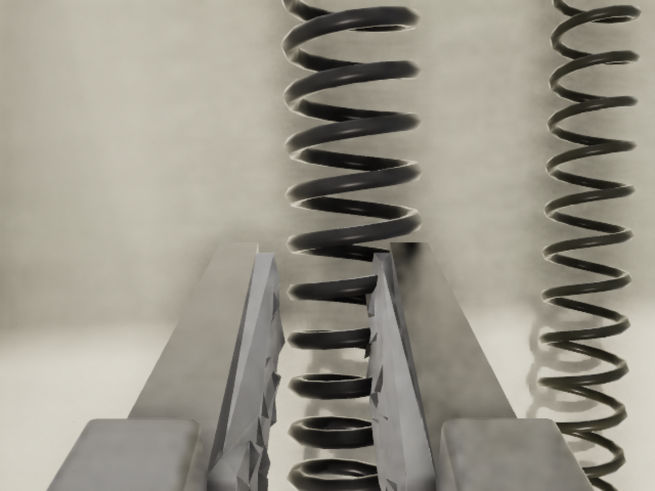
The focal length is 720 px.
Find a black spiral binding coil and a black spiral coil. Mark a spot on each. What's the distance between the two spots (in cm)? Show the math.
Black spiral binding coil: at (620, 409), depth: about 9.6 cm
Black spiral coil: at (303, 33), depth: about 8.0 cm
Offset across the image: about 6.2 cm
Depth offset = 9.6 - 8.0 = 1.6 cm
Total distance = sqrt(offset across the image^2 + depth offset^2) = sqrt(6.2^2 + 1.6^2) = 6.4 cm
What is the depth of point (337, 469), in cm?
9.4
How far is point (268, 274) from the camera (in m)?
0.077
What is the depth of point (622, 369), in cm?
9.5
